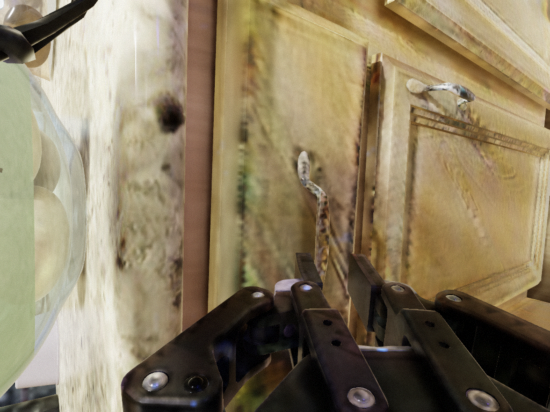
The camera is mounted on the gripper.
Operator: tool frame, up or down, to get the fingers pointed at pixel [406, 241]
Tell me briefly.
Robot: You'd move down.
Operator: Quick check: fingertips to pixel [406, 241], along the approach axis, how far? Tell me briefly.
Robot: About 0.174 meters.
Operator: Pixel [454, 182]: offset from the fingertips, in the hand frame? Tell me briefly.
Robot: It's 0.204 meters right, 0.007 meters up and 0.245 meters forward.
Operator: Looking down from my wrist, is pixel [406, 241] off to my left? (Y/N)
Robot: N
